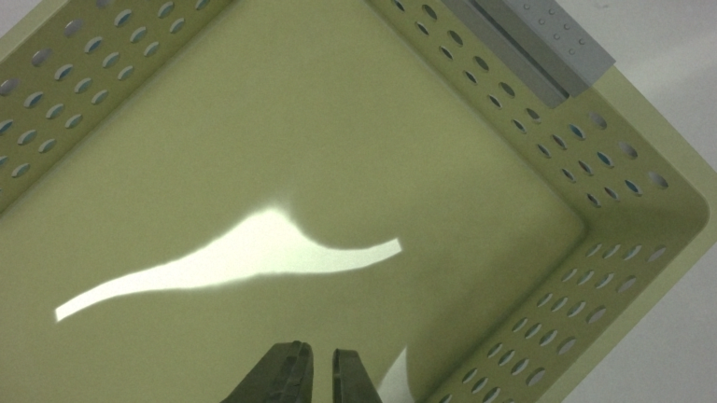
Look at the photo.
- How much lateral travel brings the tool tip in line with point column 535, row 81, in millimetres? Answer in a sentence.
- In the left-right direction, point column 535, row 81 is displaced from the claw by 74 mm to the right.
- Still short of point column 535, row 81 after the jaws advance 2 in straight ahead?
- yep
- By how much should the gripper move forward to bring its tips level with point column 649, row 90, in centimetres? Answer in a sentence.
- Along the tool axis, point column 649, row 90 sits beyond the tool tip by 24.3 cm.
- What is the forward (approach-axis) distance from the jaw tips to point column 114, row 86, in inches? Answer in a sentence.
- To be level with point column 114, row 86, the gripper must still advance 5.6 in.
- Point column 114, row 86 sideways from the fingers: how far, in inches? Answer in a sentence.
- Measured sideways from the fingers, the position of point column 114, row 86 is 3.8 in to the left.
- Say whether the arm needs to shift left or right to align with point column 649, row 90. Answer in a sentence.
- Relative to my fingers, point column 649, row 90 is on my right.
